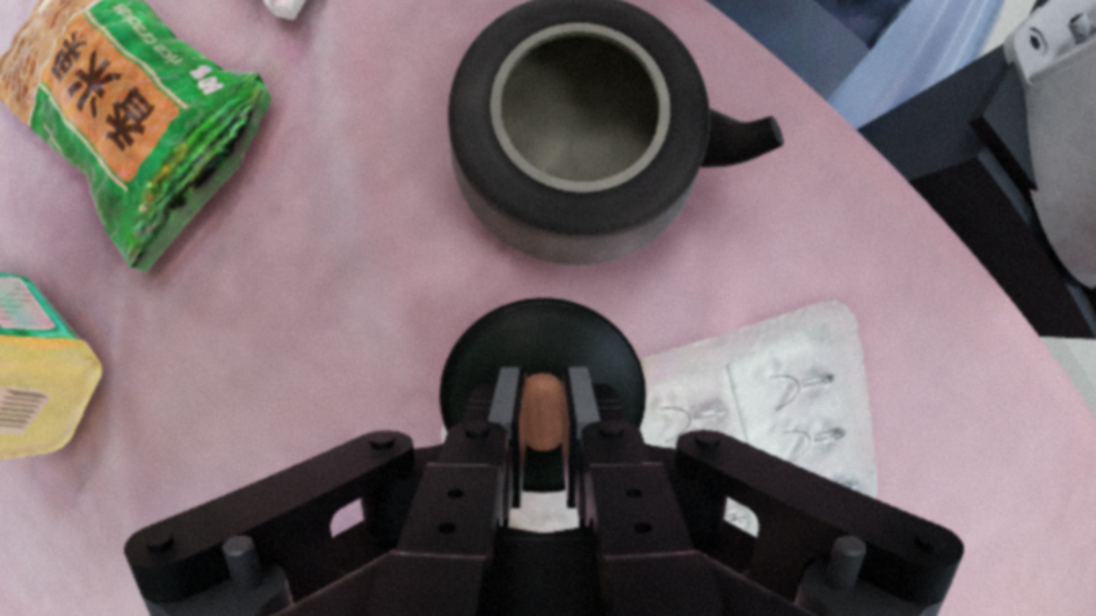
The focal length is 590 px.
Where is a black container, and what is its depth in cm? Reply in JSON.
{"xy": [588, 167], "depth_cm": 23.4}
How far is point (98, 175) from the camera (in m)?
0.226
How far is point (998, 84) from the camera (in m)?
0.222
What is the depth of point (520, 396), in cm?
13.3
